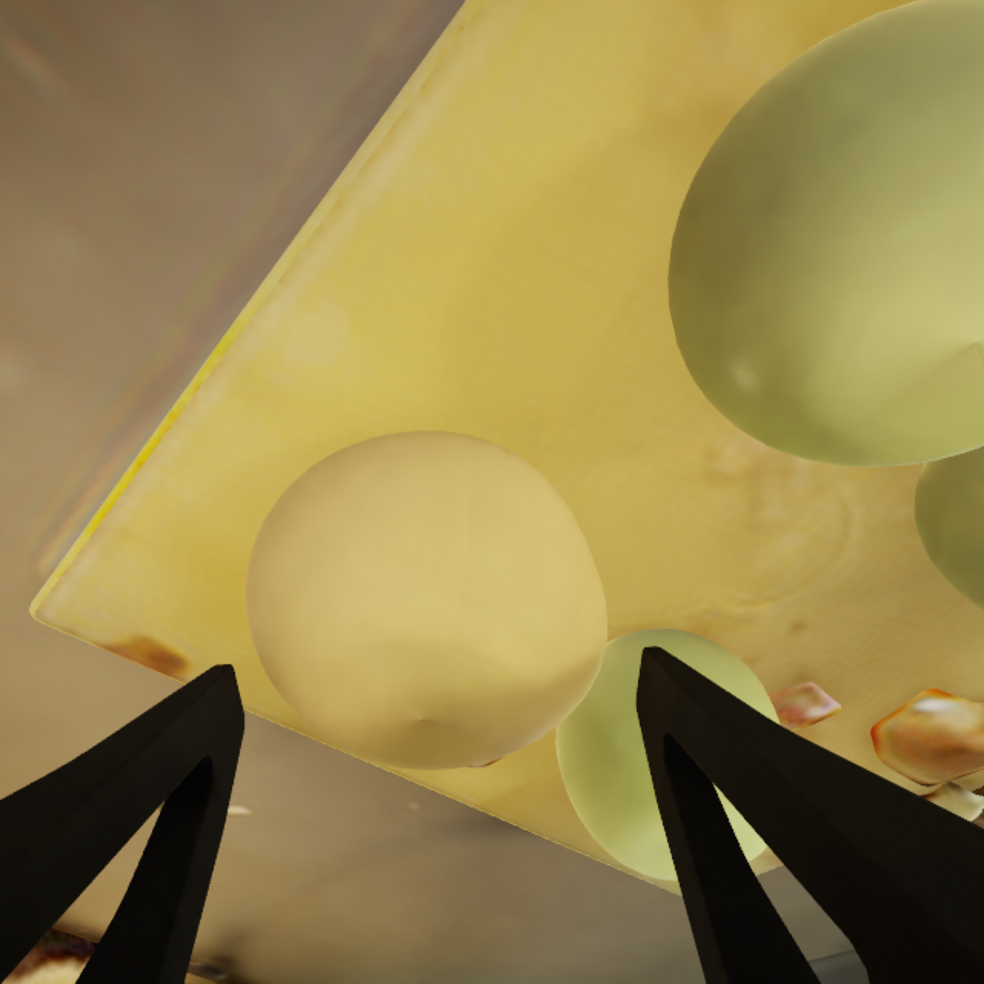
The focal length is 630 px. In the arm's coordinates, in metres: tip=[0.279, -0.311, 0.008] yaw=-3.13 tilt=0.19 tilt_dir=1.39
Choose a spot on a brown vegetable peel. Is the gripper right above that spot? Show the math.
Brown vegetable peel: at (949, 728)
Where the gripper would land: (449, 536)
Gap right in the picture ≈ 0.153 m
Gap up in the picture ≈ -0.078 m
Picture right, in the arm's axes = (cos(yaw), sin(yaw)) = (cos(-3.13), sin(-3.13)) = (-1.000, -0.012)
Picture up, in the arm's axes = (-sin(yaw), cos(yaw)) = (0.012, -1.000)
Move = gap right × picture right + gap up × picture up = 0.153 × (-1.000, -0.012) + (-0.078) × (0.012, -1.000) = (-0.154, 0.076) m
Target = tip + move = (0.279, -0.311) + (-0.154, 0.076) = (0.125, -0.235) m
Distance to move = √((-0.154)² + 0.076²) = 0.172 m
Lined up (within 0.02 m)? 0.172 ≥ 0.02, so no
